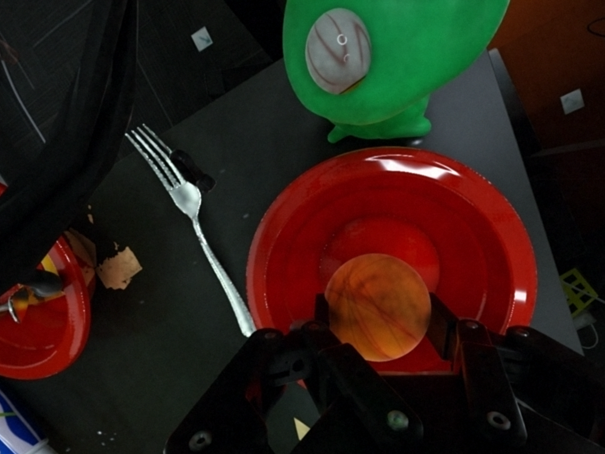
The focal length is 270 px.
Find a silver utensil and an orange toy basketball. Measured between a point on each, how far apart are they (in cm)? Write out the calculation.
Silver utensil: at (186, 192), depth ≈ 22.5 cm
Orange toy basketball: at (390, 323), depth ≈ 12.9 cm
Difference in the image plane ≈ 16.9 cm
Depth difference = 22.5 - 12.9 = 9.6 cm
Total distance = sqrt(difference in the image plane^2 + depth difference^2) = sqrt(16.9^2 + 9.6^2) = 19.4 cm
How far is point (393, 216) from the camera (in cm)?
20.3
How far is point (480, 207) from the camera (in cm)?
14.7
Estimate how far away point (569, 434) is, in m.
0.072
